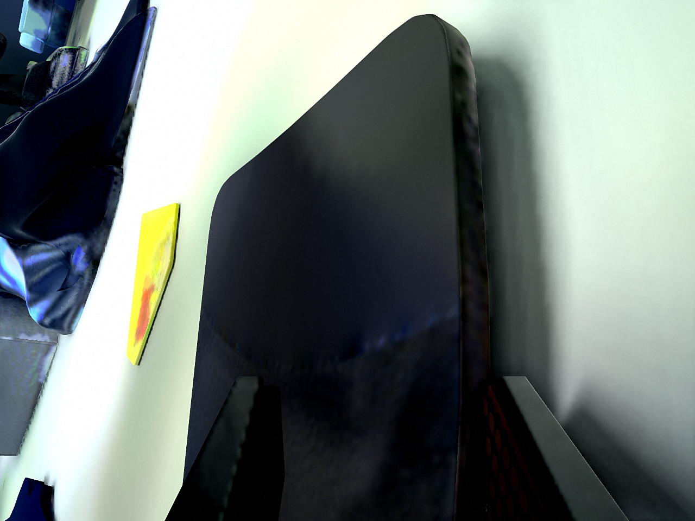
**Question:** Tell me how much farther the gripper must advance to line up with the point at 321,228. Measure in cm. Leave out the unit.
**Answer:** 6.1

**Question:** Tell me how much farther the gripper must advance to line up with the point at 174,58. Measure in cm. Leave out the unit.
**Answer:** 33.6

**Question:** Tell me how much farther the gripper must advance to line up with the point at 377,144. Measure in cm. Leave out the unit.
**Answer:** 5.3

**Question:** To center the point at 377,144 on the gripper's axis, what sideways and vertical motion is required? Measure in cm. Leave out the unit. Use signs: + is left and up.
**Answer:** -0.1, 4.2

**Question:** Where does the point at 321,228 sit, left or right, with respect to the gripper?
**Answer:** left

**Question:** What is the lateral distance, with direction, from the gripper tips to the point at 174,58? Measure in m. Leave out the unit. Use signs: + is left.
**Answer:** 0.134

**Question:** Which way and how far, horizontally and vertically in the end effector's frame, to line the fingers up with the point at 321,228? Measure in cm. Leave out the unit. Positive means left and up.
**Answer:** 1.3, 1.9

